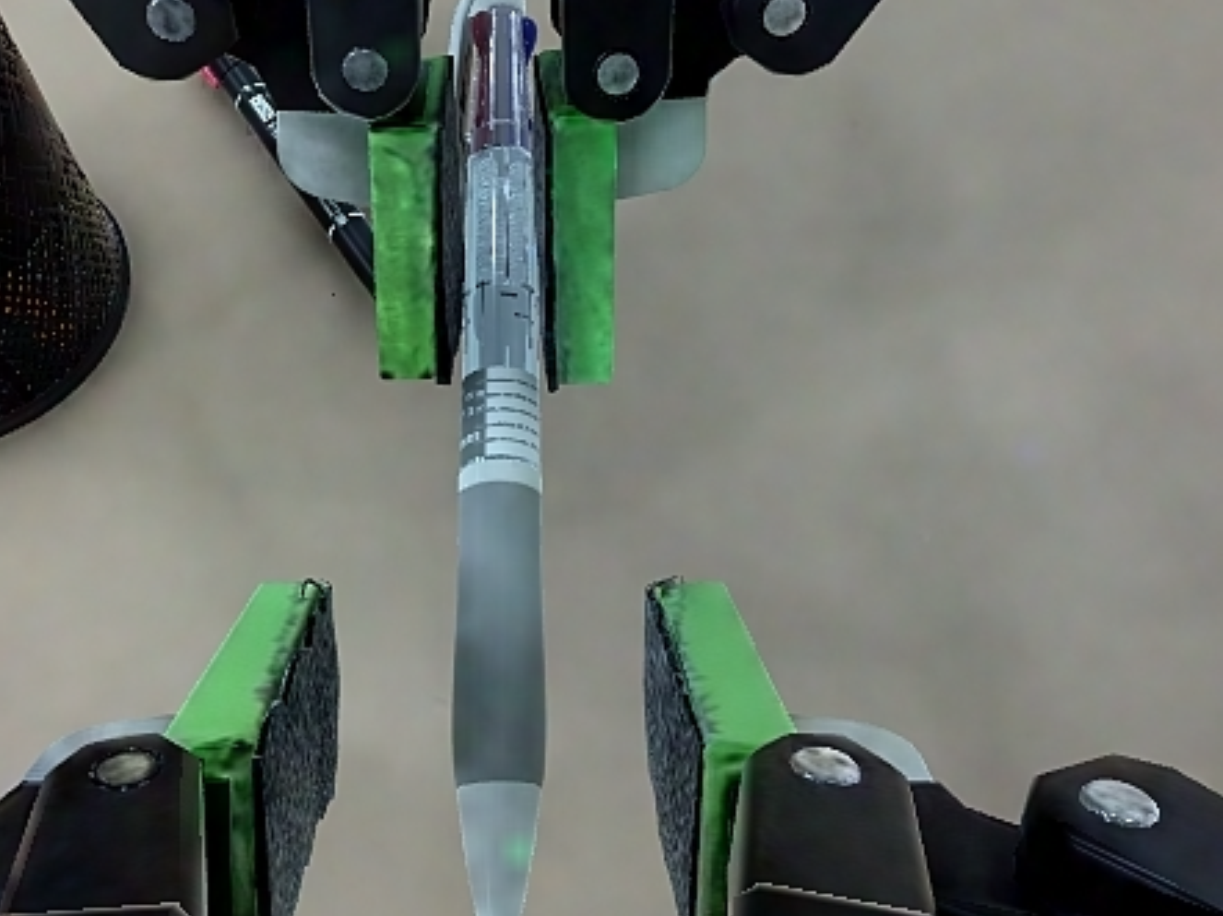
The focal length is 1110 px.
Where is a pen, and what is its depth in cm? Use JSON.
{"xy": [491, 828], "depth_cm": 11.9}
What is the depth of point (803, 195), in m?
0.293
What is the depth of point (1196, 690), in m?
0.229
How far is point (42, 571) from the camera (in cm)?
24.1
